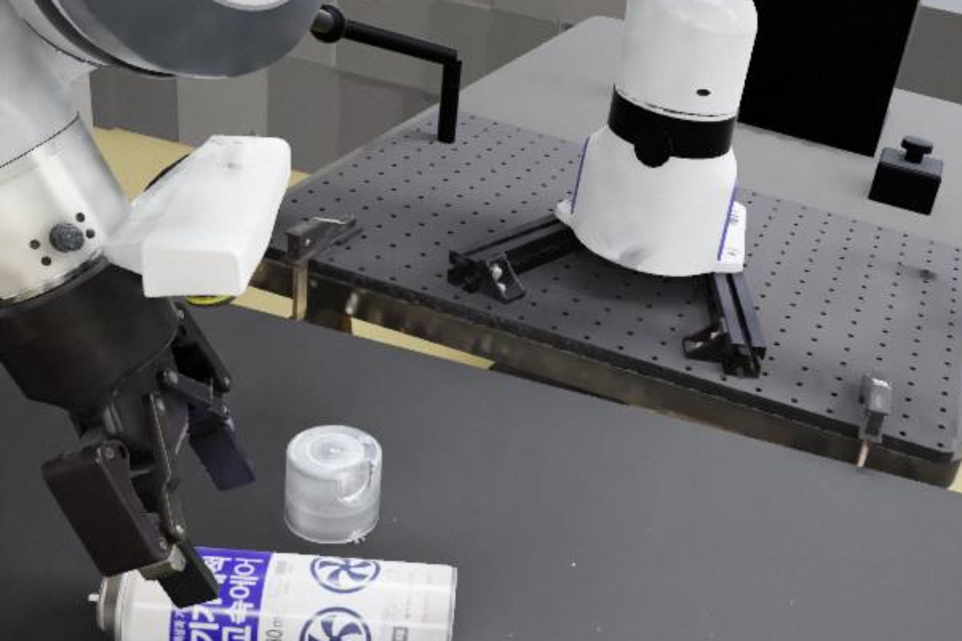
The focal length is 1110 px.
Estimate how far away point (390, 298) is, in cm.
96.1
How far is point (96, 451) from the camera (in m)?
0.46
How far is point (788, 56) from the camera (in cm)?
149.4
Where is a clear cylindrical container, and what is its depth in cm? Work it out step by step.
Location: (345, 502)
Endpoints: (330, 543), (335, 425)
Size in the image = √((335 − 330)² + (543 − 425)²) = 118 px
Real size ≈ 7.6 cm
Depth = focal length × real size / size in the image = 1110 × 7.6 / 118 = 71.5 cm
